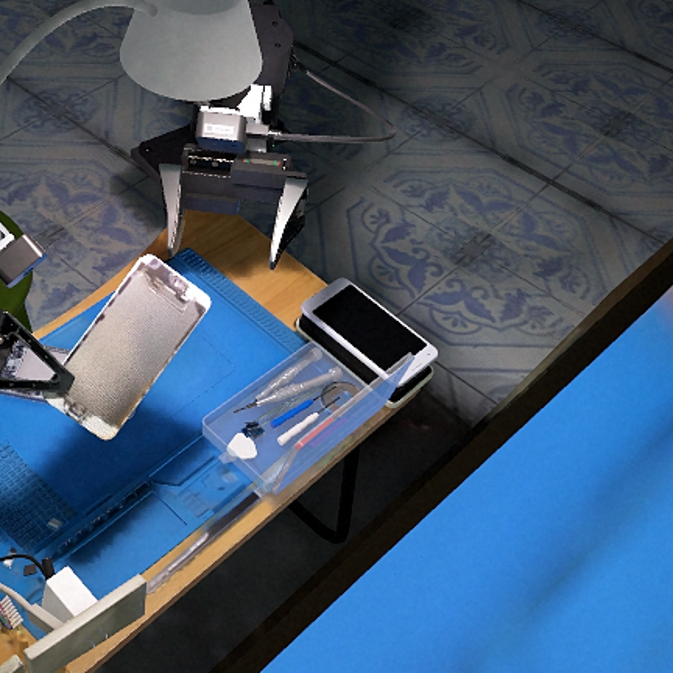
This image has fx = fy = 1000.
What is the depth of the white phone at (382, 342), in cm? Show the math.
Real size: about 15.2 cm
Edges: (317, 291), (420, 372)
Size in the image = sqrt((420 - 317)^2 + (372 - 291)^2) = 131 px
Depth = focal length * real size / size in the image = 1000 * 15.2 / 131 = 116.0 cm
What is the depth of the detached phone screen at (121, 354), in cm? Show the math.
Real size: about 15.2 cm
Edges: (73, 420), (180, 275)
Size in the image = sqrt((180 - 73)^2 + (420 - 275)^2) = 180 px
Depth = focal length * real size / size in the image = 1000 * 15.2 / 180 = 84.4 cm
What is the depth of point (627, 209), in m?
2.026
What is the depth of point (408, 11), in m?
2.484
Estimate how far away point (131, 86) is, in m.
2.202
